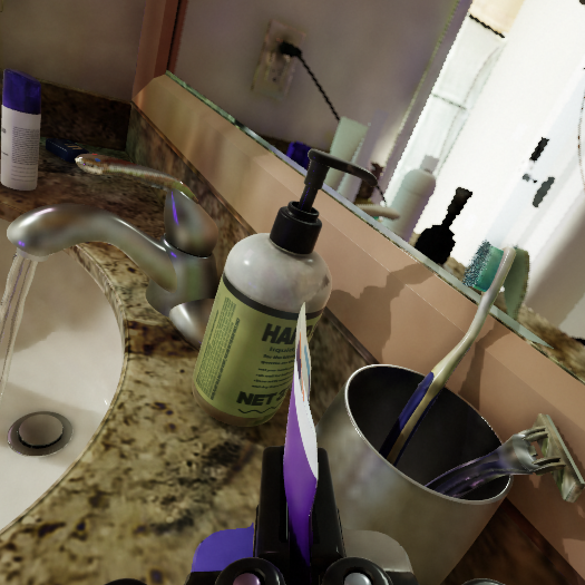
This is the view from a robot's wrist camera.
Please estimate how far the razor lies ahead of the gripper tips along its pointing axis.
Only counting the approach direction, the razor is forward of the fingertip plane by 5.3 cm.

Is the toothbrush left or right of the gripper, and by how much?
Measured left/right from the fingertips, the toothbrush sits 5.4 cm right.

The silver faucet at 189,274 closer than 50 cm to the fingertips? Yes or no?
yes

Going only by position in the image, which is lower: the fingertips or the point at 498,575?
The point at 498,575 is lower in the image.

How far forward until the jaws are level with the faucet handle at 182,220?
The forward offset of the faucet handle from the gripper's fingertips along the gripper's pointing direction is 25.4 cm.

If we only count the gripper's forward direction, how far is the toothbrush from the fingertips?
The along-axis distance from the fingertips to the toothbrush works out to 8.8 cm.

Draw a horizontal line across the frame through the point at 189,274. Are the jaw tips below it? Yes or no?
Yes.

